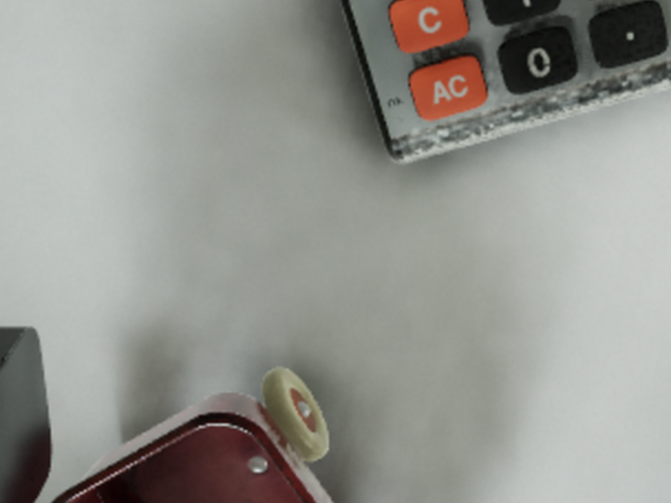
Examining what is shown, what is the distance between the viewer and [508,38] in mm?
224

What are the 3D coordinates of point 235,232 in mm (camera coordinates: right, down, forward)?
(-21, -4, 254)

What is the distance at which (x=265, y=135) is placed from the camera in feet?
0.809

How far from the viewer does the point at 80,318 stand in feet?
0.860

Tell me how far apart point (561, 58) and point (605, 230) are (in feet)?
0.147

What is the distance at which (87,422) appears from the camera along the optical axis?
271 mm

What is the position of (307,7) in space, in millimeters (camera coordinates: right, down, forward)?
(-6, -49, 237)

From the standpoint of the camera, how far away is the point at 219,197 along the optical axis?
0.825 feet

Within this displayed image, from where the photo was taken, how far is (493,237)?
0.252 meters

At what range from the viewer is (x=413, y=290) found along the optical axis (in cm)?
25.7

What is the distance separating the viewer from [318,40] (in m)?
0.239

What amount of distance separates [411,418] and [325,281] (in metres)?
0.038

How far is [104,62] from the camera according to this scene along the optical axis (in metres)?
0.243

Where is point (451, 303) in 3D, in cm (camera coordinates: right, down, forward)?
(2.5, 1.1, 25.8)

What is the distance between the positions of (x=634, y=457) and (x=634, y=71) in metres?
0.093
